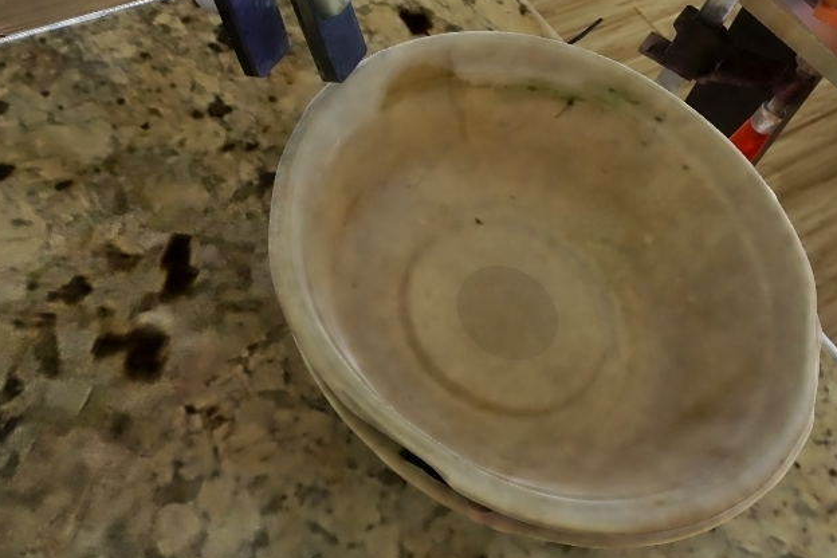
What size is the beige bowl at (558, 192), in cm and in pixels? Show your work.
Actual span: about 20.4 cm
Opposite edges: (311, 100), (785, 459)
Apparent span = sqrt((785 - 311)^2 + (459 - 100)^2) = 595 px
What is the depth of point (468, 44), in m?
0.403
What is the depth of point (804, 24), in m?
0.630
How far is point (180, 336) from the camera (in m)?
0.384
